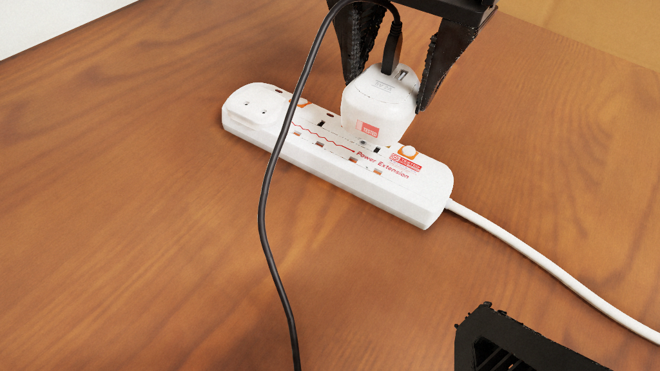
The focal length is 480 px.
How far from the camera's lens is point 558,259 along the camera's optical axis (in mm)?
383

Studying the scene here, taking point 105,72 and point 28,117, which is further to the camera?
point 105,72

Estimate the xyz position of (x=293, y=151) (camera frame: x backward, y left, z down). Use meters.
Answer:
(-0.397, 0.030, -0.029)

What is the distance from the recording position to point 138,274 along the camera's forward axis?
0.321 metres

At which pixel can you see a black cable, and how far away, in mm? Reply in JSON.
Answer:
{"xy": [293, 342], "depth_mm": 262}

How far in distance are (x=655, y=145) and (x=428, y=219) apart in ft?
1.021

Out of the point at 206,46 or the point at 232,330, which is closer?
the point at 232,330

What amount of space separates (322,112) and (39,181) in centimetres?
23.0

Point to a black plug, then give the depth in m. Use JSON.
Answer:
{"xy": [393, 60], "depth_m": 0.327}

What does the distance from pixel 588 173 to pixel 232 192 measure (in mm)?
337

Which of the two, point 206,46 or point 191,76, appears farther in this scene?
point 206,46

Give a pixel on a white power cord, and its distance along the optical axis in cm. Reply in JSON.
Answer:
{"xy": [599, 301], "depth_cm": 35.1}

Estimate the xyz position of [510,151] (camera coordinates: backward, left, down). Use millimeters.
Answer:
(-467, -177, -34)

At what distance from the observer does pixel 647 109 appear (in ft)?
1.825

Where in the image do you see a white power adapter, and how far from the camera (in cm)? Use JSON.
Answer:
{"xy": [378, 107], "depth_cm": 31.5}

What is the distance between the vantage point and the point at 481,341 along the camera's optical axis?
172 mm

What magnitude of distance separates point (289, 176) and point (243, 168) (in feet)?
0.125

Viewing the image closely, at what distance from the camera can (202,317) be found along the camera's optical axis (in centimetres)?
30.7

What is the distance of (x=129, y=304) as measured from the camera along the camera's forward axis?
306 millimetres

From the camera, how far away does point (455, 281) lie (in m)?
0.354

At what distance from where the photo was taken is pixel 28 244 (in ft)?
1.064
